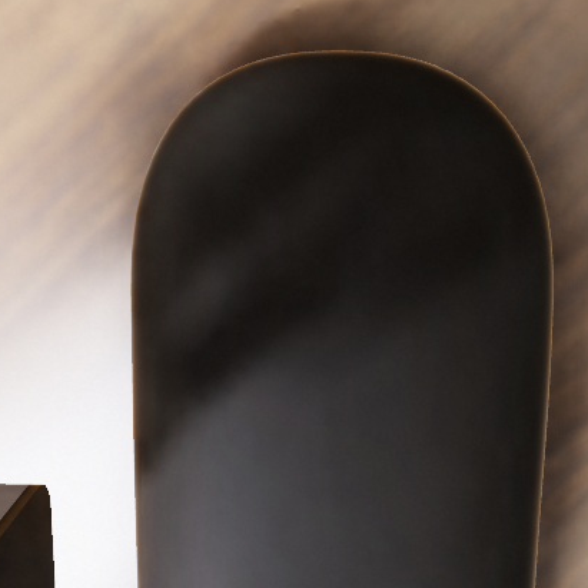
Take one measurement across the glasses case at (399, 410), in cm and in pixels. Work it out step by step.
True span ≈ 6.6 cm
Edges: (133, 416), (547, 408)
Span in the image = √((547 − 133)² + (416 − 408)²) = 414 px
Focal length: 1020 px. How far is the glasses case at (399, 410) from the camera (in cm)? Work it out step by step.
Depth = focal length × true span / span in the image = 1020 × 6.6 / 414 = 16.3 cm
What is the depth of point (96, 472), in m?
0.198
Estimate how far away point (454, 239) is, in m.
0.156
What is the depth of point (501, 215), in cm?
15.7
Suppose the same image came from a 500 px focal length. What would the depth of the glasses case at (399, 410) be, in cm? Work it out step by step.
Depth = focal length × true span / span in the image = 500 × 6.6 / 414 = 8.0 cm
